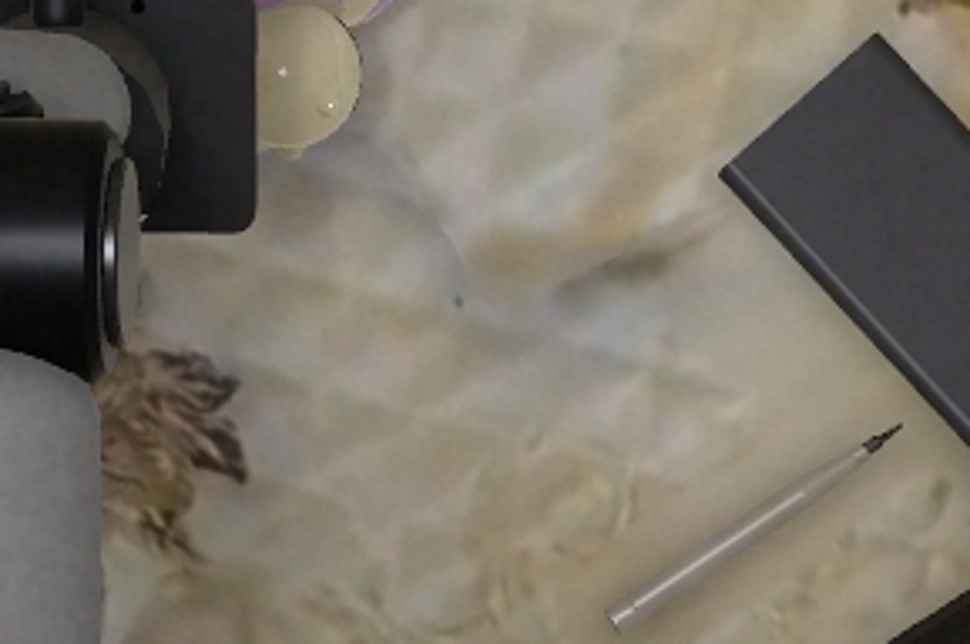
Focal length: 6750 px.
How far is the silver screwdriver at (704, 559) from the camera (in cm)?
195.7
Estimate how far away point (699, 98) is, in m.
1.948
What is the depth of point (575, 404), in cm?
193.0
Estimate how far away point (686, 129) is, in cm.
194.6
